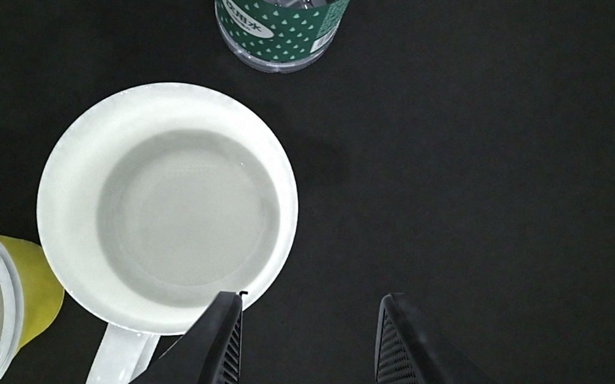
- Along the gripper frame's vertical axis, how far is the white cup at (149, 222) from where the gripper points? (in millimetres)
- The gripper should go 23 mm down.
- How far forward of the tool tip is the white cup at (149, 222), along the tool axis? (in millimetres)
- It's 116 mm.
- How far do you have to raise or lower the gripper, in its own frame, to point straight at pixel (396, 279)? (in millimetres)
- It's 60 mm down.
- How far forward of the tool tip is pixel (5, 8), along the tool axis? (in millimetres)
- It's 157 mm.
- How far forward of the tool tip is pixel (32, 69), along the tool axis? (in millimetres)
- It's 145 mm.
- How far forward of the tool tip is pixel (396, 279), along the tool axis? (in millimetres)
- It's 125 mm.
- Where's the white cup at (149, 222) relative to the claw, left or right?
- Left for the white cup at (149, 222).
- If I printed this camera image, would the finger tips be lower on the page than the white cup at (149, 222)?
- Yes.
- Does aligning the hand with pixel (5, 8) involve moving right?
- no
